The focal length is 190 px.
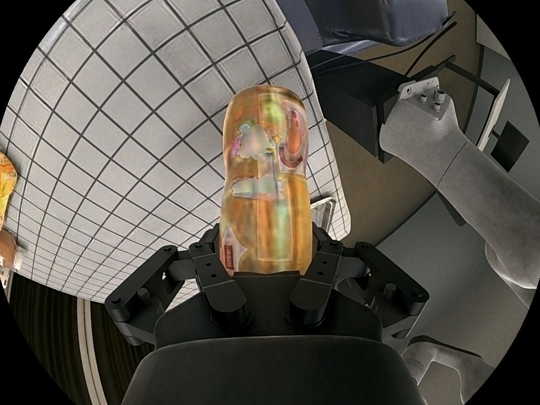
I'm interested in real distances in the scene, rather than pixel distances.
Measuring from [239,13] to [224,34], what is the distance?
0.026m

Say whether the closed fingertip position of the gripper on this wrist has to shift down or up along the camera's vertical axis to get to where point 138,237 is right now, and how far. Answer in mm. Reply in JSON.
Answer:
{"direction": "down", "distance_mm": 31}

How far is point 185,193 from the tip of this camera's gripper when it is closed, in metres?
0.153

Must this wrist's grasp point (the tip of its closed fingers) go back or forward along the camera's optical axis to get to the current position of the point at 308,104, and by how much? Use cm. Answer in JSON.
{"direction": "forward", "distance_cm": 7.2}

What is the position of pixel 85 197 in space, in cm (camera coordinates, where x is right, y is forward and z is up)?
(-24.3, 17.2, 0.7)

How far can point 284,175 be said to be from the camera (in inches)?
4.37

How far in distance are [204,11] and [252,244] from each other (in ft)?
0.653

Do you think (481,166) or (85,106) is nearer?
(85,106)

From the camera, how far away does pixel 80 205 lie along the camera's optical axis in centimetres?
17.4

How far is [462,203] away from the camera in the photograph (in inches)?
7.53

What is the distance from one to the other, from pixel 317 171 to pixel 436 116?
0.768 ft

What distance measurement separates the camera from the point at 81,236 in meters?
0.203

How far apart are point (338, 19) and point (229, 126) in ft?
1.032

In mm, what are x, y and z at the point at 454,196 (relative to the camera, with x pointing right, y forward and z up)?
(290, 205, 9)

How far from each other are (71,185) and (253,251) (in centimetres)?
25.0

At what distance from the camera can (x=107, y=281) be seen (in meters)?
0.306

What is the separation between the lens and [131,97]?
13.3 centimetres

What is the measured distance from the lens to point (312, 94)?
0.707 feet

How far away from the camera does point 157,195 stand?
229mm

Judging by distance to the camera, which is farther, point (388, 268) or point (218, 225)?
point (218, 225)

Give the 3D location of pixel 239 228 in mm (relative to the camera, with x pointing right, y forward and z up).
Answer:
(-17, 106, -15)

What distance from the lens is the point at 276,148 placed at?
0.110 metres

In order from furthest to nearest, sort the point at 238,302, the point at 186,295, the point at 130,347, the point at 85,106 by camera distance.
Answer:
the point at 130,347 > the point at 186,295 > the point at 85,106 > the point at 238,302

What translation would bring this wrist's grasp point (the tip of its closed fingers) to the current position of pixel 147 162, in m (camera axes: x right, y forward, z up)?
(-0.139, 0.039, 0.072)

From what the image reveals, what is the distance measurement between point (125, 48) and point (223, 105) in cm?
12.2

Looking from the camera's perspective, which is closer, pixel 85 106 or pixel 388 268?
pixel 388 268

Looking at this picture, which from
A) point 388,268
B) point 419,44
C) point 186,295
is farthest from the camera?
point 186,295
